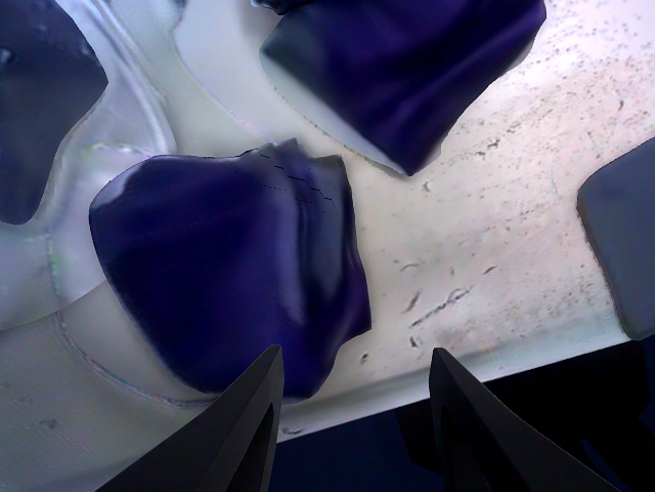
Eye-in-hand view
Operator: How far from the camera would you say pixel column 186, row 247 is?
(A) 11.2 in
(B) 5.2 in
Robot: (A)
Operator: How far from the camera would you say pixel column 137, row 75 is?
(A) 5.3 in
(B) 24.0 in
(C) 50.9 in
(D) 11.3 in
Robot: (D)
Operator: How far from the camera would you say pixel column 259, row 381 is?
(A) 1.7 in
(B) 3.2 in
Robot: (B)
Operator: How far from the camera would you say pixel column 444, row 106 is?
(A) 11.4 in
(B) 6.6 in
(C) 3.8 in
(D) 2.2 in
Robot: (A)
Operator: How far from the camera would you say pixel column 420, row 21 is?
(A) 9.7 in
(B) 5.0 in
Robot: (A)
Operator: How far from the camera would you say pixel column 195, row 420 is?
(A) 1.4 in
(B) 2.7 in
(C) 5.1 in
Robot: (B)
